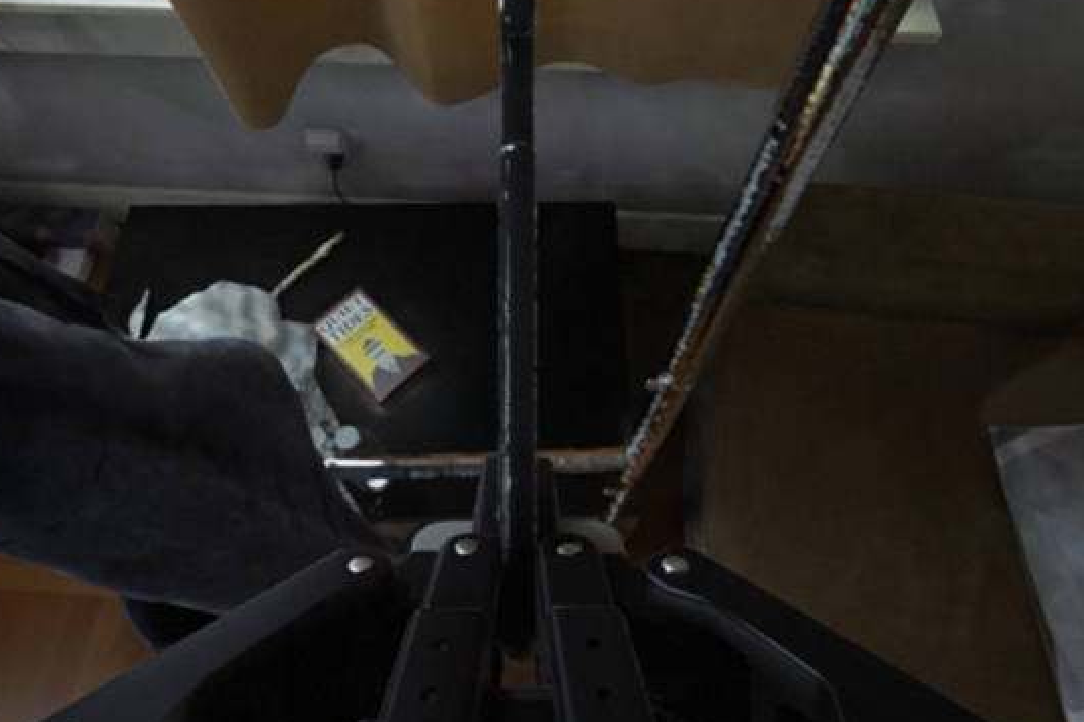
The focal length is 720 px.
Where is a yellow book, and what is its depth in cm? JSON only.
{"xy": [357, 325], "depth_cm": 118.2}
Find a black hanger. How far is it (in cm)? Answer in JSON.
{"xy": [521, 297], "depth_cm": 13.1}
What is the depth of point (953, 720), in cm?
9.2
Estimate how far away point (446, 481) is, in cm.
107.7
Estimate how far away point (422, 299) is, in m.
1.23
